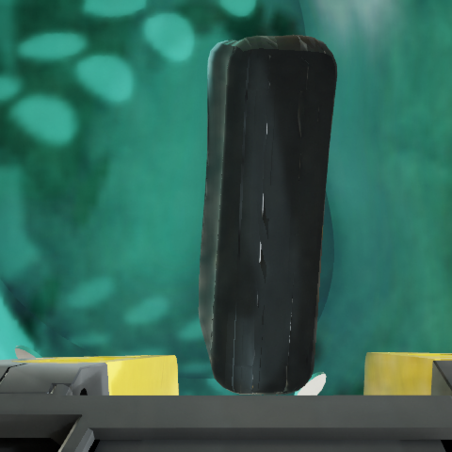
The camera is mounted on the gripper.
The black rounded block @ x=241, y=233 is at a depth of 18 centimetres.
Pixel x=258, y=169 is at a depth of 18 centimetres.
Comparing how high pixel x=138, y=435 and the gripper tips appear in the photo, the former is lower.
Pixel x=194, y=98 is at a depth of 23 centimetres.
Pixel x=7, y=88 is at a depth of 22 centimetres.
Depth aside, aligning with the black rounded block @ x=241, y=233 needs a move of 1 centimetre to the left and 3 centimetres up.
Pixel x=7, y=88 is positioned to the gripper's left.
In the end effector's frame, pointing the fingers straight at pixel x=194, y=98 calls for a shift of 3 centimetres to the left and 7 centimetres up.
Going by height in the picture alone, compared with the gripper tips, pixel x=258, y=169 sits higher.
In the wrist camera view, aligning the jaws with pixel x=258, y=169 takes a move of 0 centimetres to the left and 5 centimetres up.
